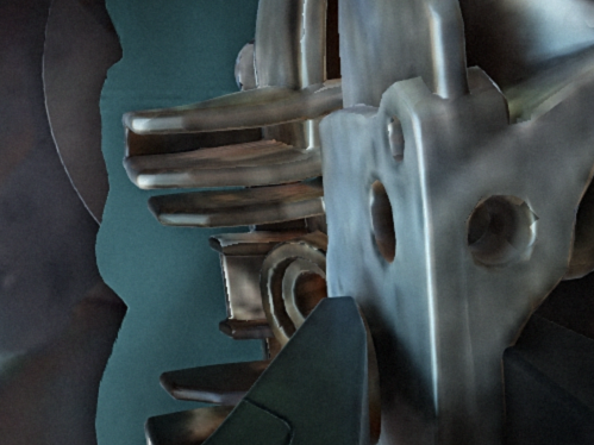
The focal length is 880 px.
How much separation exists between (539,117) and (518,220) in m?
0.011

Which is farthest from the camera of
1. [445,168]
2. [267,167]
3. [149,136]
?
[149,136]

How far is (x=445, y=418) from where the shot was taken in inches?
3.36

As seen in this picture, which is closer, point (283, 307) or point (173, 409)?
point (283, 307)

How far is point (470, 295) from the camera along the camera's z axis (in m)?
0.084

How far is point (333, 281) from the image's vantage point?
4.97 inches

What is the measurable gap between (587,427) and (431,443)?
21 mm

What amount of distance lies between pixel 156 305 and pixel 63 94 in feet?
0.172

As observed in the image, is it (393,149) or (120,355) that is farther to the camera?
(120,355)

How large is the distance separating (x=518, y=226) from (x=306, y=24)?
2.08 inches

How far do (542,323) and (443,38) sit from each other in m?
0.032

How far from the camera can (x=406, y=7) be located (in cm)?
8.8

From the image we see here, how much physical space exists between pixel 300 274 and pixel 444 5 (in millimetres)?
78

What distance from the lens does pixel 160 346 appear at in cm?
19.7

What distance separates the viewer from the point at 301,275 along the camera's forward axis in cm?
15.3

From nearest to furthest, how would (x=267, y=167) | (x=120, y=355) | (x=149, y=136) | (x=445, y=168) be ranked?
1. (x=445, y=168)
2. (x=267, y=167)
3. (x=149, y=136)
4. (x=120, y=355)

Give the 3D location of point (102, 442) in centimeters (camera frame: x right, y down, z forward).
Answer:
(-4.4, 5.0, 19.8)

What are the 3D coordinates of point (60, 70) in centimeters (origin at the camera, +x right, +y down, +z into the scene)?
(-5.4, -3.4, 20.1)

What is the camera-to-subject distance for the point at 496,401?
8.6 centimetres

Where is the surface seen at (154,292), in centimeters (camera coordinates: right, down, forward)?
(-3.2, 1.6, 19.7)

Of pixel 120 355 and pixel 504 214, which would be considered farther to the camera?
pixel 120 355

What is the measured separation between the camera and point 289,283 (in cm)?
15.5

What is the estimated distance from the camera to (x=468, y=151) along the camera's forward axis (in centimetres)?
8.3
